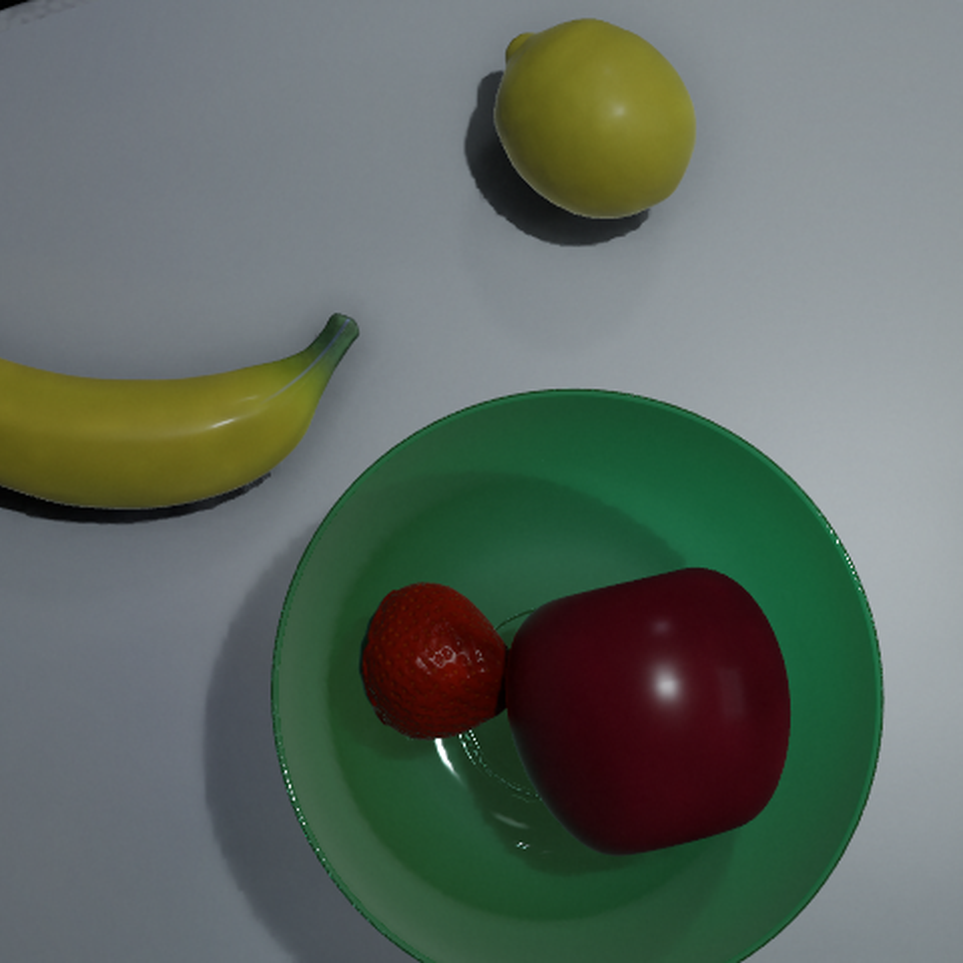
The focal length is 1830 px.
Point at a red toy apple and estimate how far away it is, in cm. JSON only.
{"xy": [651, 757], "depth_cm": 45.8}
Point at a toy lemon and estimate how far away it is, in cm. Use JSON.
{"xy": [612, 129], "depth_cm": 50.9}
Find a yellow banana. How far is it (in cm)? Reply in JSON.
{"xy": [261, 424], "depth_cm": 52.3}
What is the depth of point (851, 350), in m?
0.55
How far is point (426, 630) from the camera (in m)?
0.49
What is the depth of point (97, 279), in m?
0.57
